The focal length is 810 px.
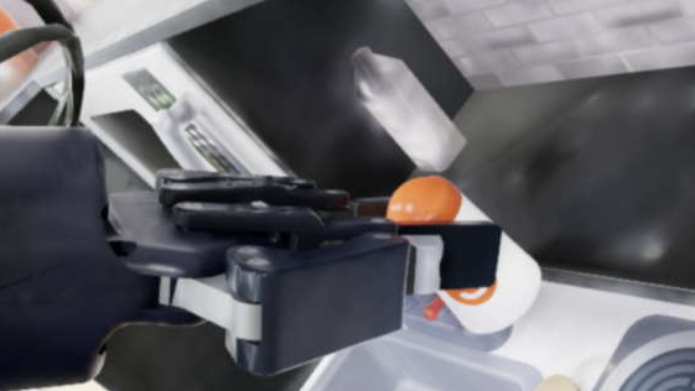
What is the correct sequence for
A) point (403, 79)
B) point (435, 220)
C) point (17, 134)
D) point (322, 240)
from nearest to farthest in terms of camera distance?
point (17, 134) → point (322, 240) → point (435, 220) → point (403, 79)

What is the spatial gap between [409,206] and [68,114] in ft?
0.379

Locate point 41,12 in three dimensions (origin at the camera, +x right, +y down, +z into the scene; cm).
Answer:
(-7.6, -4.6, 20.3)

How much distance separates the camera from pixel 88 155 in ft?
0.711

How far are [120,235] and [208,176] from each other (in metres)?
0.085

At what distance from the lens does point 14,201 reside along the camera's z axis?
0.202 meters

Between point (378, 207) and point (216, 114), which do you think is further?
point (216, 114)

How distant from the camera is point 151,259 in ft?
0.687

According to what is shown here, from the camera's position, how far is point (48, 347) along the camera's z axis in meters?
0.208

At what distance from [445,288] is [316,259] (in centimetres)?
7.4

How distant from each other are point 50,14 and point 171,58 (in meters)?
0.208

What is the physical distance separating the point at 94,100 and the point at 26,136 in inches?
14.70

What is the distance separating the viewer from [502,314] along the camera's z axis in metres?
0.282

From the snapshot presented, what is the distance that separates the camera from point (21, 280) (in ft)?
0.655

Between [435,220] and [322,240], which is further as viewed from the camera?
[435,220]

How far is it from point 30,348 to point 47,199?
0.038 m

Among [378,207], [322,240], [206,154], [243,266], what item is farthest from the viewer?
[206,154]

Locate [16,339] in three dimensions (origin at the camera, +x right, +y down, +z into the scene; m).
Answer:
(-0.083, 0.036, 0.204)

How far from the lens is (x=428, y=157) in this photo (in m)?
0.447

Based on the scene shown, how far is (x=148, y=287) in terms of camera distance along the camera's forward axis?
21.2 cm

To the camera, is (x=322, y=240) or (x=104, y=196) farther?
(x=322, y=240)

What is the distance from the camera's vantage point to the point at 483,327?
287 millimetres

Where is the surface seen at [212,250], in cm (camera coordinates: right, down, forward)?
(-3.6, 1.5, 21.6)
